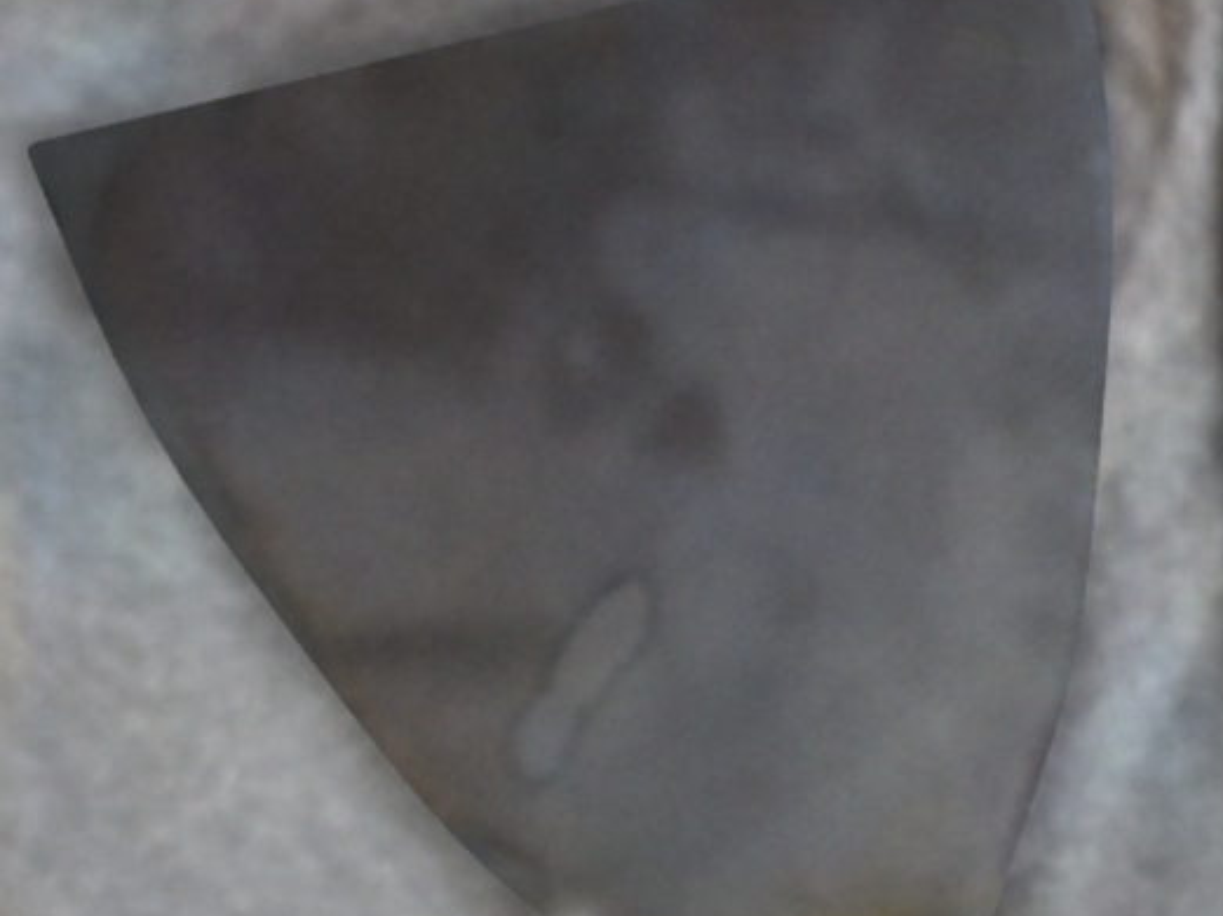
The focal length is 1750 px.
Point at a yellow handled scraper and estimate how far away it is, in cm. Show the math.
Location: (792, 604)
Edge pixels: (215, 530), (1093, 530)
Apparent size = 1093 - 215 = 878 px
Physical size: about 8.2 cm
Depth = focal length * physical size / apparent size = 1750 * 8.2 / 878 = 16.3 cm
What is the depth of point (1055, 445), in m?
0.167
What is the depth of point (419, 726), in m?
0.164
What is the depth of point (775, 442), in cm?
16.4
